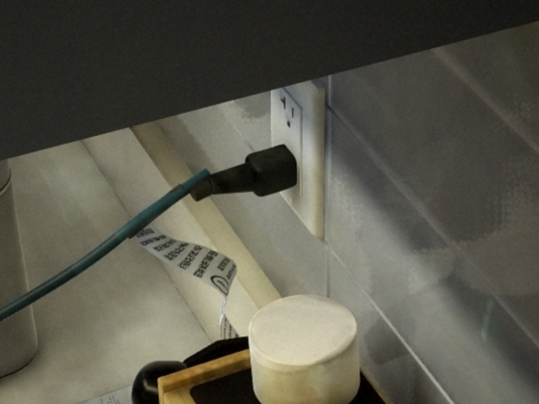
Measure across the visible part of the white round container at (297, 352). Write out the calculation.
Real size ≈ 6.1 cm
Edges: (250, 358), (358, 354)
Size in pixels = √((358 - 250)² + (358 - 354)²) = 108 px
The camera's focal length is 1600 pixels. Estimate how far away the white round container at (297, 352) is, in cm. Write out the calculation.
Depth = focal length · real size / size in pixels = 1600 · 6.1 / 108 = 90.4 cm
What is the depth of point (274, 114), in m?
1.024
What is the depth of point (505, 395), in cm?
83.4
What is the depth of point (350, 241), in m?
0.980
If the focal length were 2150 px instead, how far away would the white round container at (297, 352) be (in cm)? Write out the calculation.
Depth = focal length · real size / size in pixels = 2150 · 6.1 / 108 = 121.4 cm
